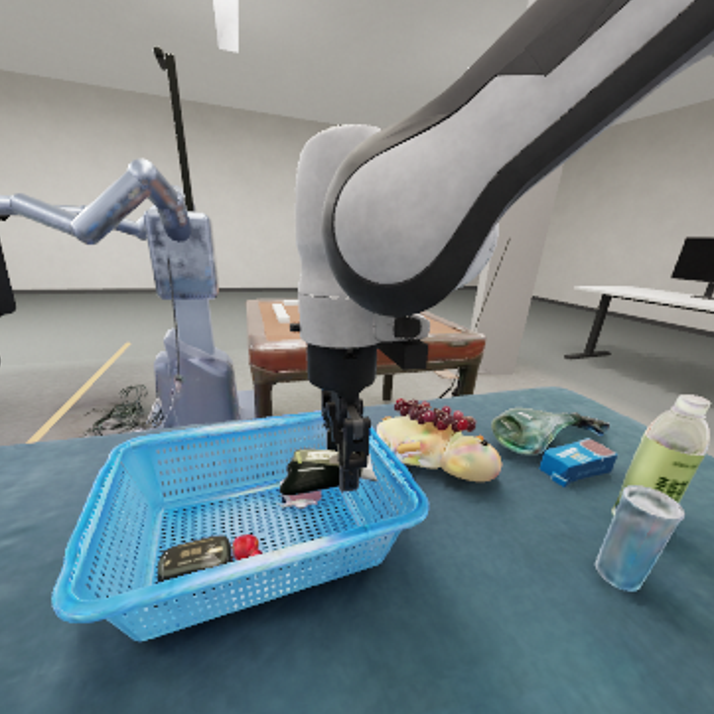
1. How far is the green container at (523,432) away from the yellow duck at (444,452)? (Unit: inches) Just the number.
6.8
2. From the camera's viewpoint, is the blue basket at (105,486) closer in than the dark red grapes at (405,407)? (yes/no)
yes
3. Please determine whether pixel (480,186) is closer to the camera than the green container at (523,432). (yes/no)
yes
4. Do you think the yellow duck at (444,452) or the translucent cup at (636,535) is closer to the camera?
translucent cup
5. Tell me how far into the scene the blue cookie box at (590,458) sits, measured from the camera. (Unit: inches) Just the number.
22.8
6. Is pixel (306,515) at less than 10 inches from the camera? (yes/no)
no
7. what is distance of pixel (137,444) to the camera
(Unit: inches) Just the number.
18.0
